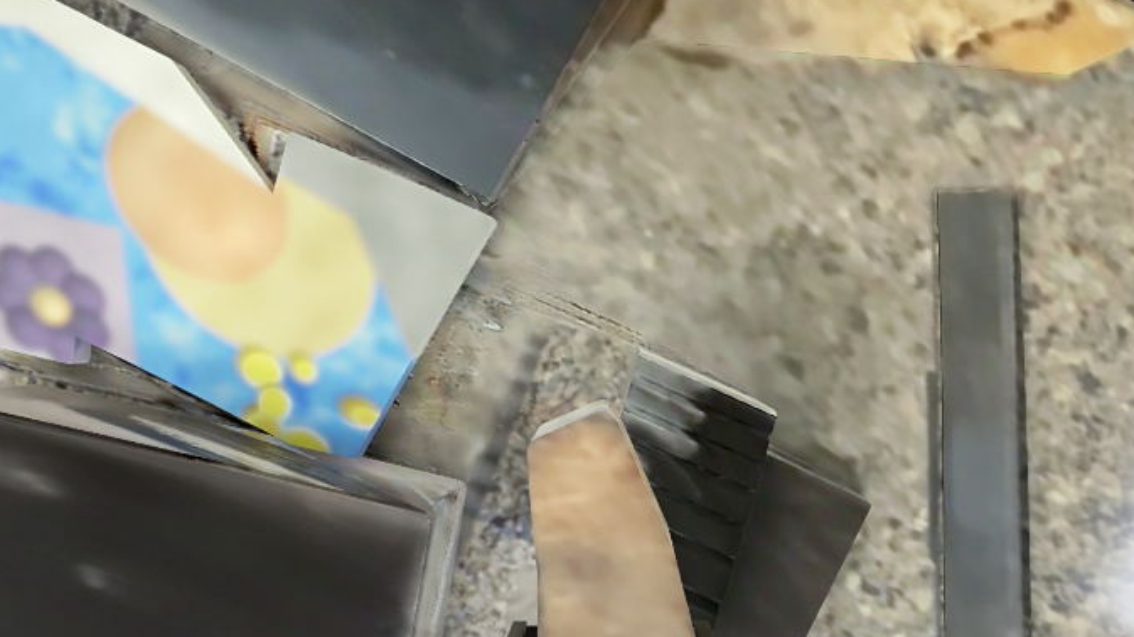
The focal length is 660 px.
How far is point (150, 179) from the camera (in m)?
0.290
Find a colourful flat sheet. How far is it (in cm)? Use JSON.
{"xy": [300, 305], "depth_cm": 29.0}
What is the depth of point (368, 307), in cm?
28.9
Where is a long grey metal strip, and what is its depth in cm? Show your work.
Pixel: (973, 250)
Endpoints: (942, 489), (1027, 487)
Span in pixels = √((1027 - 942)² + (489 - 487)²) = 85 px
Actual span ≈ 3.7 cm
Distance from the camera = focal length × actual span / span in pixels = 660 × 3.7 / 85 = 28.7 cm
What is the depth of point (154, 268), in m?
0.291
